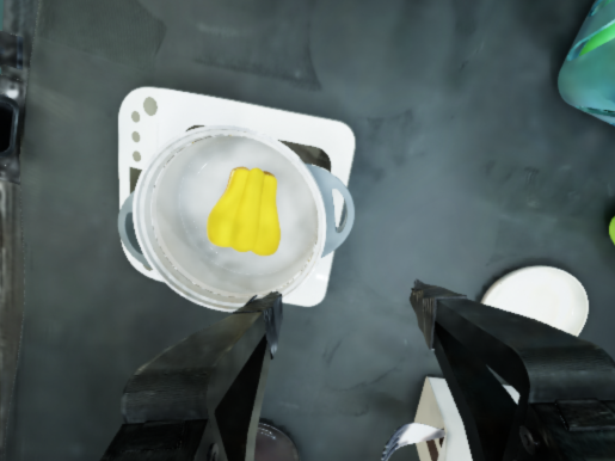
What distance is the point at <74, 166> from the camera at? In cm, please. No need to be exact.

Approx. 27 cm.

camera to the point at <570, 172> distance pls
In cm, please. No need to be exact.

Approx. 24 cm.

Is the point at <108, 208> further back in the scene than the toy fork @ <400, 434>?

Yes.

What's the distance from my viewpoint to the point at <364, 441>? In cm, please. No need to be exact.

Approx. 34 cm.

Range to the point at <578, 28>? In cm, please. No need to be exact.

Approx. 21 cm.

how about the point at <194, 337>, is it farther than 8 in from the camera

No.

